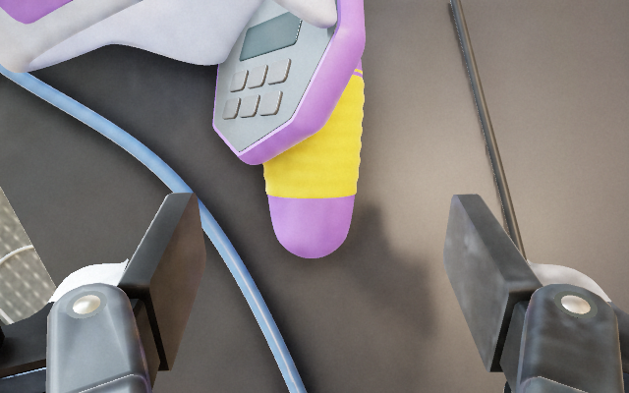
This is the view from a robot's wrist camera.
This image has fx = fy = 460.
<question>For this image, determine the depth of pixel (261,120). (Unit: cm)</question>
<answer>13.3</answer>
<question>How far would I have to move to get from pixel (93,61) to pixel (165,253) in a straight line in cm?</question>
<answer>12.2</answer>
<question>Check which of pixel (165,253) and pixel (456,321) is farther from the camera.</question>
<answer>pixel (456,321)</answer>
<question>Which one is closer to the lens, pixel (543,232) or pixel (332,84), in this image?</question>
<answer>pixel (332,84)</answer>
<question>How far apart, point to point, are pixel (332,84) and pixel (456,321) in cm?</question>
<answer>10.2</answer>
